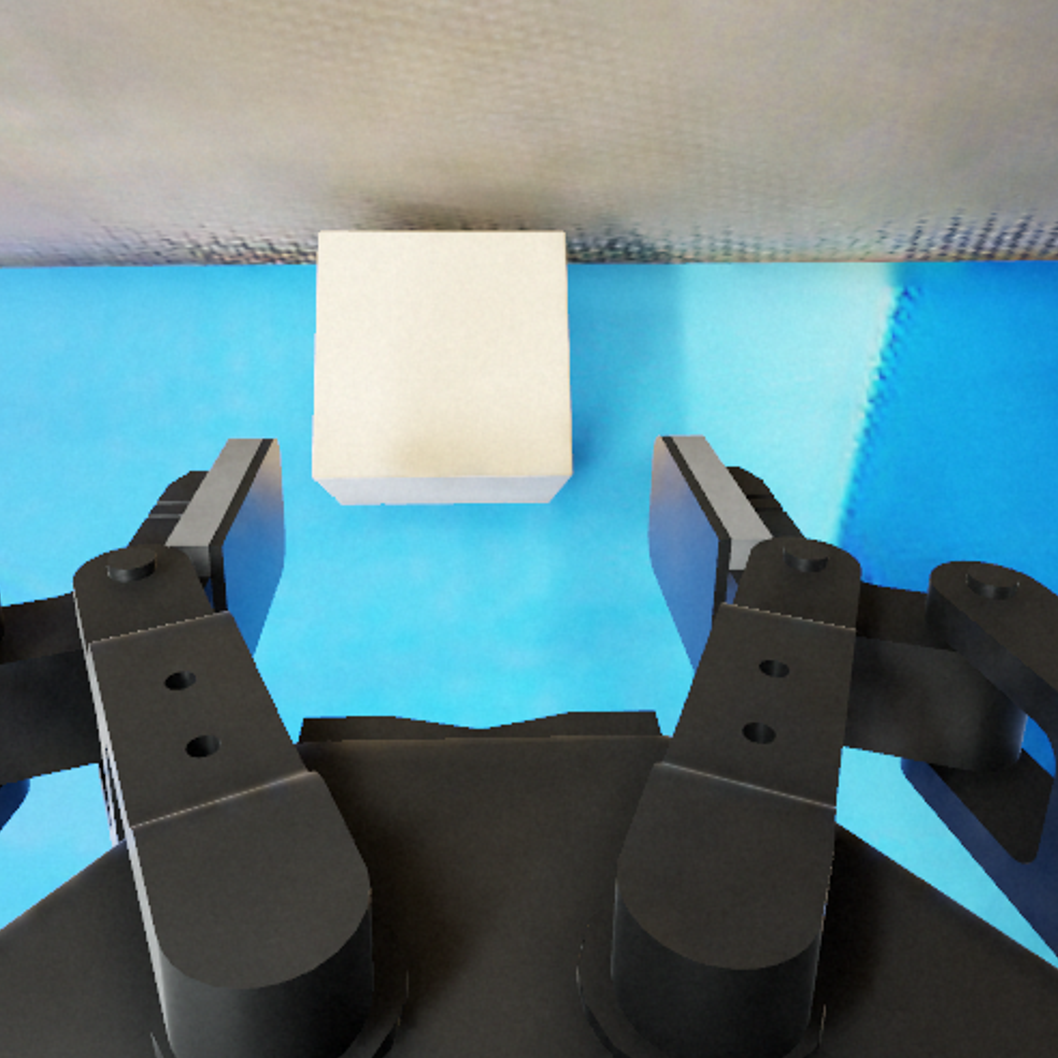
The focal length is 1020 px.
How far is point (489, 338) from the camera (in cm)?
19.5
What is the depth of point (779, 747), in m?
0.07
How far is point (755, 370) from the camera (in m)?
0.25
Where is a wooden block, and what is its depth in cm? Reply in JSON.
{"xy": [478, 392], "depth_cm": 19.3}
